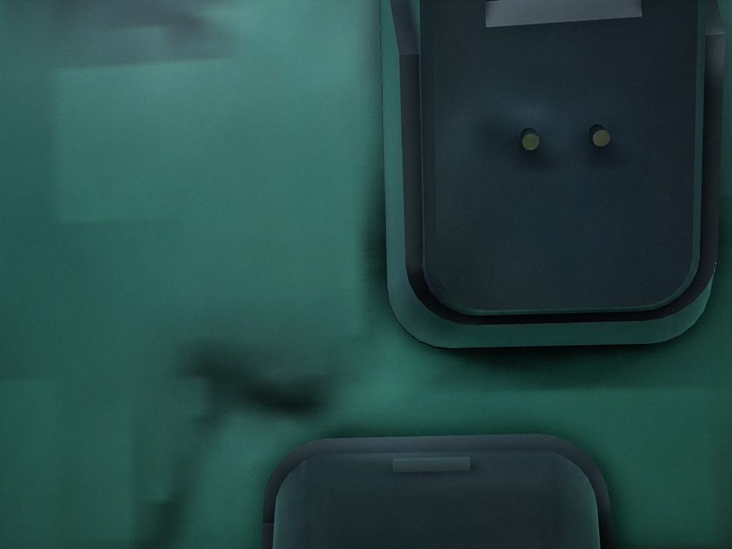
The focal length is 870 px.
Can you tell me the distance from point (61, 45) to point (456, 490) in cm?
8.5

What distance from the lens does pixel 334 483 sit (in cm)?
9.7

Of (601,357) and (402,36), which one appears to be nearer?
(402,36)

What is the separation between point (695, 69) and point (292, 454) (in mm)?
63

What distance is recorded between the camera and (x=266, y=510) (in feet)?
0.352

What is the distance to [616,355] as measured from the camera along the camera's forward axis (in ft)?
0.375

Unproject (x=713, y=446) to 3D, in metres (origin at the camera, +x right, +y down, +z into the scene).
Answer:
(0.045, 0.022, 0.112)

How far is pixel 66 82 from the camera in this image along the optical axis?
12.6 cm

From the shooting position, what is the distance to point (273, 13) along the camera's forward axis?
0.123m

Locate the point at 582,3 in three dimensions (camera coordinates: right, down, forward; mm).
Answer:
(20, -26, 82)

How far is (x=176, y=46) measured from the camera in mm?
125

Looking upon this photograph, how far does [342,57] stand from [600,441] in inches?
2.47

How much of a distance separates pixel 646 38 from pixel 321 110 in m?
0.051

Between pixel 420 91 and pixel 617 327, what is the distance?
36 millimetres

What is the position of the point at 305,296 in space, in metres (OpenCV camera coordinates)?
(-0.008, 0.003, 0.120)

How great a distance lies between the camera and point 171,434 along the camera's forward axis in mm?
121

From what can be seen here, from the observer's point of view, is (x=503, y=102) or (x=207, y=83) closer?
(x=503, y=102)

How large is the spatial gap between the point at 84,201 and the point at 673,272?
8.1 centimetres

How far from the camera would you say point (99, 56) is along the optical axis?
126mm

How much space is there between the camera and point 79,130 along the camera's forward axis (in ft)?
0.412

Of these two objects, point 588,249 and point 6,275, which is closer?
point 588,249
